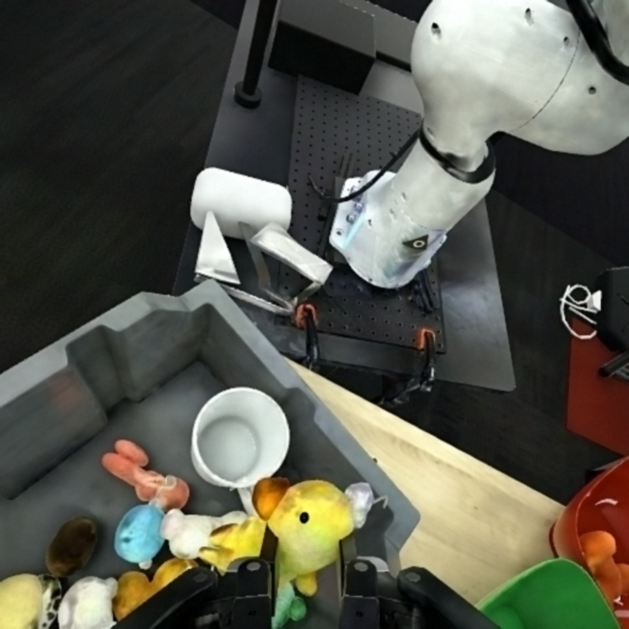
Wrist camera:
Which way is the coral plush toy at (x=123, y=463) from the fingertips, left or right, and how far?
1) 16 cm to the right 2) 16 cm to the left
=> 2) 16 cm to the left
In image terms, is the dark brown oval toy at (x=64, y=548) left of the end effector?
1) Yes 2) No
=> 1) Yes
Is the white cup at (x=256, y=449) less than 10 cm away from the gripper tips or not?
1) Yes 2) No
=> 2) No
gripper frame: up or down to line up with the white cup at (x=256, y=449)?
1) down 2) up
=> 1) down
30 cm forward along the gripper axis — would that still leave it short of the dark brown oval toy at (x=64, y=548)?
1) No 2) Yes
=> 1) No
